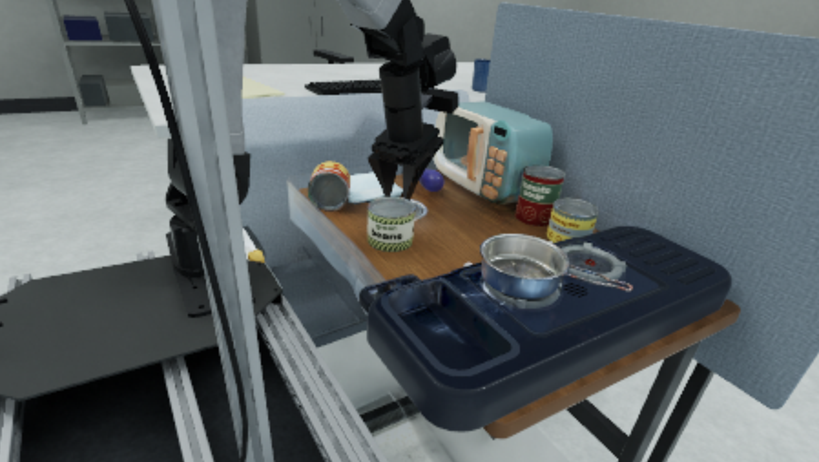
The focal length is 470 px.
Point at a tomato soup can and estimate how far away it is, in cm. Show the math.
Location: (533, 192)
Endpoints: (531, 224), (546, 166)
Apparent span = √((546 - 531)² + (224 - 166)²) = 60 px
Actual span ≈ 10.4 cm
Depth = focal length × actual span / apparent span = 470 × 10.4 / 60 = 81.5 cm
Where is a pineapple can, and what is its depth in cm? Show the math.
Location: (573, 229)
Endpoints: (549, 220), (596, 220)
Apparent span = 596 - 549 = 47 px
Actual span ≈ 6.7 cm
Depth = focal length × actual span / apparent span = 470 × 6.7 / 47 = 67.0 cm
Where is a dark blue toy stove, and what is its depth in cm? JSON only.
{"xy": [498, 366], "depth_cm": 41.8}
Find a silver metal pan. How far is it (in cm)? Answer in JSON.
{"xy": [504, 252], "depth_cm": 56.4}
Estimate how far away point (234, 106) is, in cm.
48.9
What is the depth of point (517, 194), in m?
0.81
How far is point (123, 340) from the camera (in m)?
0.45
